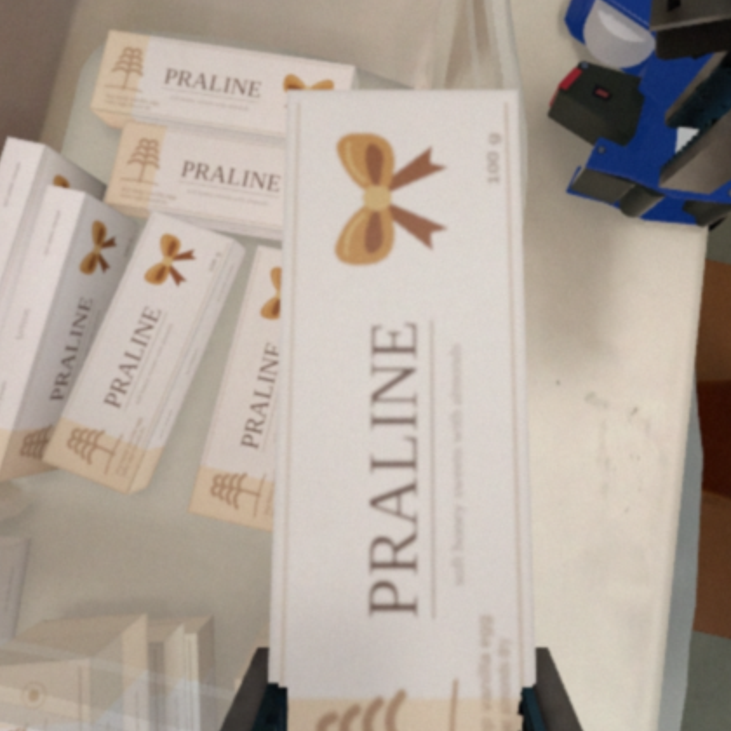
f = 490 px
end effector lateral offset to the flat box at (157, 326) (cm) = left by 14.0
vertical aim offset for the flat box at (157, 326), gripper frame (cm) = up by 6.4
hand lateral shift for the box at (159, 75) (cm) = left by 14.8
